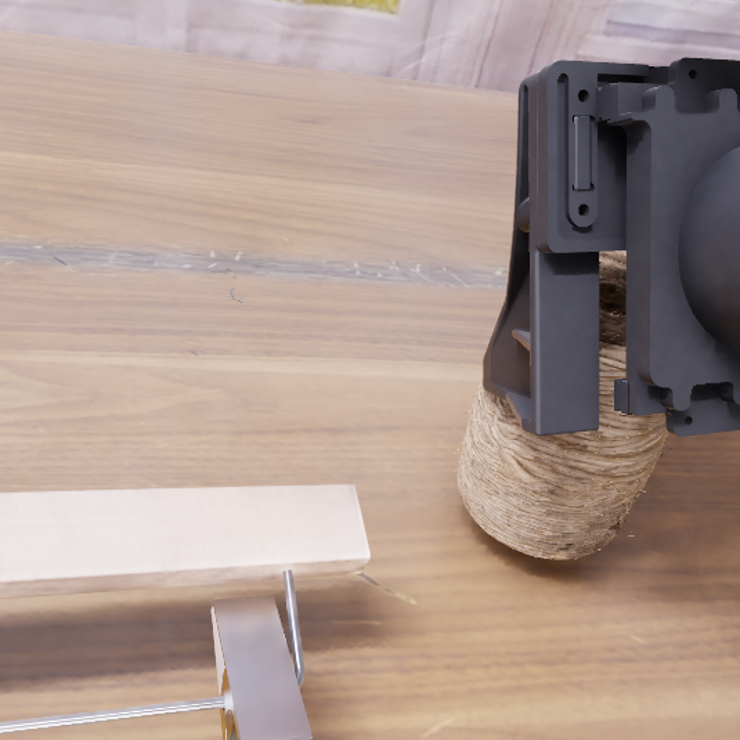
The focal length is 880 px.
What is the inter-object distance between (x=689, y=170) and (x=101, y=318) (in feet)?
0.97

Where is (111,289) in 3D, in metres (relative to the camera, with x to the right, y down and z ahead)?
(-0.131, -0.041, 0.444)

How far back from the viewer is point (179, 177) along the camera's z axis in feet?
1.74

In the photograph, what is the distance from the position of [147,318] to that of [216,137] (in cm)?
19.1

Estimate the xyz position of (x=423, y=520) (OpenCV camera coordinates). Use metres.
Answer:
(0.023, 0.063, 0.373)

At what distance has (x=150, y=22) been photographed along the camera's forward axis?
2.121 feet

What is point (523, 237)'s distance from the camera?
0.27m

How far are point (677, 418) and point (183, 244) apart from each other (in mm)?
318

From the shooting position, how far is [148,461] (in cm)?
36.9

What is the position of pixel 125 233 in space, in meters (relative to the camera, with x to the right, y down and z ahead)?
(-0.134, -0.075, 0.481)

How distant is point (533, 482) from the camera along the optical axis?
0.32m

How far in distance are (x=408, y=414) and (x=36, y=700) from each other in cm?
20.0

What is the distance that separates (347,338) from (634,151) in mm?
242

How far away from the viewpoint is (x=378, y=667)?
321 millimetres

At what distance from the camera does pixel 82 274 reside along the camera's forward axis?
44.9 centimetres

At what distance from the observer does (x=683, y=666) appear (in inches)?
13.58

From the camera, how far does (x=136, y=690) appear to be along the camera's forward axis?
29.8 cm
